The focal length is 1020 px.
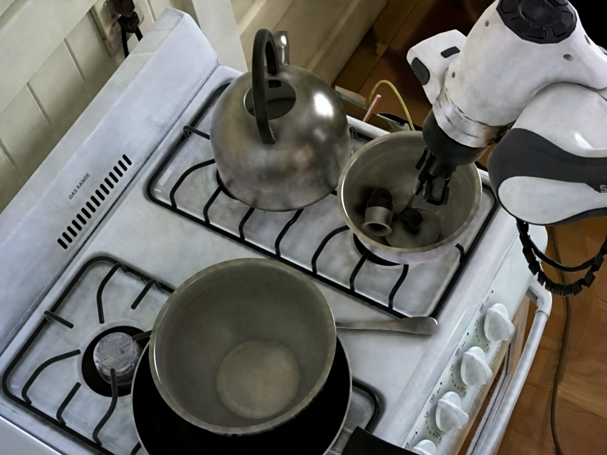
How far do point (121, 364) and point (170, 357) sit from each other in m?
0.141

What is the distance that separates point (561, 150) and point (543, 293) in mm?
609

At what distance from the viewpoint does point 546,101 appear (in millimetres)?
935

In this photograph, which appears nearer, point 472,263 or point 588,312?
point 472,263

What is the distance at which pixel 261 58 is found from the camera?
3.998 ft

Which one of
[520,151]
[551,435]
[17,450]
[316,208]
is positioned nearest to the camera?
[17,450]

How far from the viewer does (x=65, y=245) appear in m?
1.393

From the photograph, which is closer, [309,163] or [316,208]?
[309,163]

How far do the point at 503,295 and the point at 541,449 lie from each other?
2.846ft

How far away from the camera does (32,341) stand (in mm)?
1361

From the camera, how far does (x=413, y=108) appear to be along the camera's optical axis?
2.587 m

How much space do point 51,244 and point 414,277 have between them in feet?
1.605

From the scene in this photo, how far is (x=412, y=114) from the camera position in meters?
2.578

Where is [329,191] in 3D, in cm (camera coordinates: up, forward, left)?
(4.8, 137.8, -3.5)

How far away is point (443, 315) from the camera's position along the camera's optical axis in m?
1.306

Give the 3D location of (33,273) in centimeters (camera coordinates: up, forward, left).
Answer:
(-6.1, 136.3, 35.9)

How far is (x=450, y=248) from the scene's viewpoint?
1.262m
